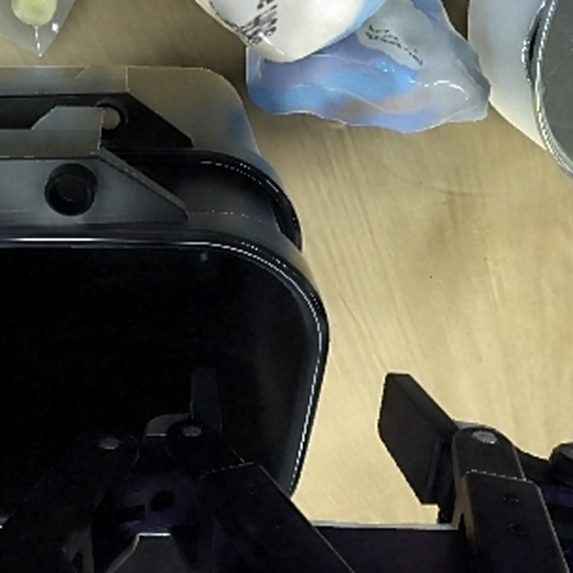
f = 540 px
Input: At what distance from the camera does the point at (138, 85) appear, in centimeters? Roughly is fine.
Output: Estimated at 25 centimeters.
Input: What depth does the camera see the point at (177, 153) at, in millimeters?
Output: Maybe 164 millimeters.
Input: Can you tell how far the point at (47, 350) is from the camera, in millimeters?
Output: Looks like 251 millimeters.
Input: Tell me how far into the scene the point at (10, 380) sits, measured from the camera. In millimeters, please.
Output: Maybe 231 millimeters.
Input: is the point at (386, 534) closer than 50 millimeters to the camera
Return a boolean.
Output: False
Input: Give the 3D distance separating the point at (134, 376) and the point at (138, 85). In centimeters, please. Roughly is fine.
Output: The distance is about 13 centimeters.
